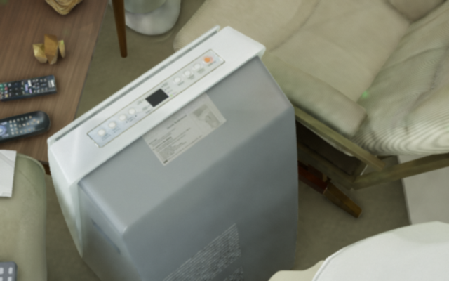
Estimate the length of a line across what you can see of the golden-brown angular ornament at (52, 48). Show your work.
True span ~ 7.0 cm
Edge pixels: (33, 48), (64, 48)
Apparent span = 64 - 33 = 31 px
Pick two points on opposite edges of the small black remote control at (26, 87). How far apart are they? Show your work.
True span ~ 4.6 cm
Edge pixels: (25, 78), (28, 97)
Apparent span = sqrt((28 - 25)**2 + (97 - 78)**2) = 19 px
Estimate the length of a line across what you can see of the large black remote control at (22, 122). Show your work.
True span ~ 5.4 cm
Edge pixels: (20, 114), (26, 137)
Apparent span = sqrt((26 - 20)**2 + (137 - 114)**2) = 24 px
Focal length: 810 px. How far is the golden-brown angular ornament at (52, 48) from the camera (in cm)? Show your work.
Depth = focal length * true span / apparent span = 810 * 7.0 / 31 = 182.9 cm
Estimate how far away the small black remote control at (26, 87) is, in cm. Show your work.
Depth = focal length * true span / apparent span = 810 * 4.6 / 19 = 196.1 cm
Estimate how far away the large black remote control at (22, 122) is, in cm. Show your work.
Depth = focal length * true span / apparent span = 810 * 5.4 / 24 = 182.2 cm
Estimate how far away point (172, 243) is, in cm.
169.0
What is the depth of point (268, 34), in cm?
213.5
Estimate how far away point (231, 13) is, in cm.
214.0
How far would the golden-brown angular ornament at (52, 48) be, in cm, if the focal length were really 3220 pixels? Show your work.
Depth = focal length * true span / apparent span = 3220 * 7.0 / 31 = 727.1 cm
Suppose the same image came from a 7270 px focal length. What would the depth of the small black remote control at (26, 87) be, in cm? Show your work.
Depth = focal length * true span / apparent span = 7270 * 4.6 / 19 = 1760.1 cm
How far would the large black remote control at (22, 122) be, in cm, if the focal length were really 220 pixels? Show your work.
Depth = focal length * true span / apparent span = 220 * 5.4 / 24 = 49.5 cm
